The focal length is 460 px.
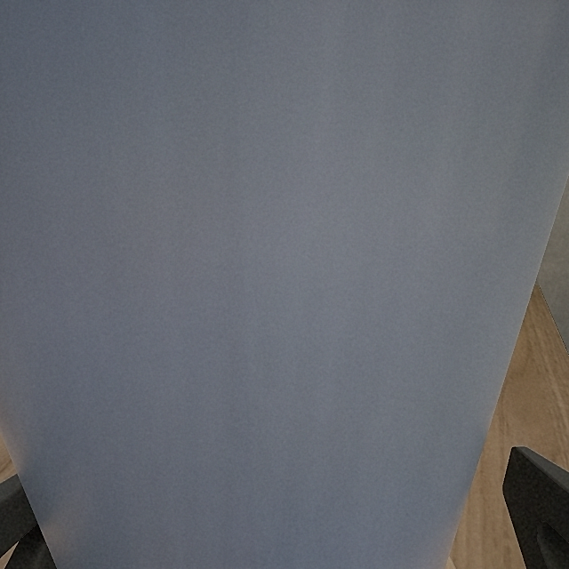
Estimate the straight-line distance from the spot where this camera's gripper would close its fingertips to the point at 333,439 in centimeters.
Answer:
7.1

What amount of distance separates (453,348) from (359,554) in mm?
26

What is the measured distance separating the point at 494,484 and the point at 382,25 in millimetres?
296

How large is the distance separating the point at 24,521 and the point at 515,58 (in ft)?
0.34

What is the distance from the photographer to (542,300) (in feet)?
1.60

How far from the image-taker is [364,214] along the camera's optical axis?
0.03 meters

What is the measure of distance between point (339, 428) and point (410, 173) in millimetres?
23

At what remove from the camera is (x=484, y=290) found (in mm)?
41

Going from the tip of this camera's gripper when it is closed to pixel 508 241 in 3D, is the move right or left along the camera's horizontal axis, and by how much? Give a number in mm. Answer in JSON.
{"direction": "right", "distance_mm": 18}

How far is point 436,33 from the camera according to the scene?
0.091 ft

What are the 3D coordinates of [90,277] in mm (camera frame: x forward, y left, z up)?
(33, 14, 0)

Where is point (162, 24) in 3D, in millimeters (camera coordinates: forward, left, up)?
(25, 7, 14)

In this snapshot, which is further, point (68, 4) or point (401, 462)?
point (401, 462)

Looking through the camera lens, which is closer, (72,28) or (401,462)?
(72,28)

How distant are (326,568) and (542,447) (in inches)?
11.79

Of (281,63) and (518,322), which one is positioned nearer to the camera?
(281,63)

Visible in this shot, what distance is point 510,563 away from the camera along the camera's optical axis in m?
0.22

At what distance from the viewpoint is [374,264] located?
0.111 ft

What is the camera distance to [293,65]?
0.087 ft

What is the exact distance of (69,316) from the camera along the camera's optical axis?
0.04 metres

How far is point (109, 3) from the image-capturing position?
0.98 inches

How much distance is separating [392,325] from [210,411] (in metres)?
0.02

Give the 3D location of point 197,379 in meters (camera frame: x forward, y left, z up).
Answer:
(0.037, 0.007, -0.008)

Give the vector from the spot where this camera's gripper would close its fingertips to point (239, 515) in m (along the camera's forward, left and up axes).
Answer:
(-0.062, 0.006, 0.020)
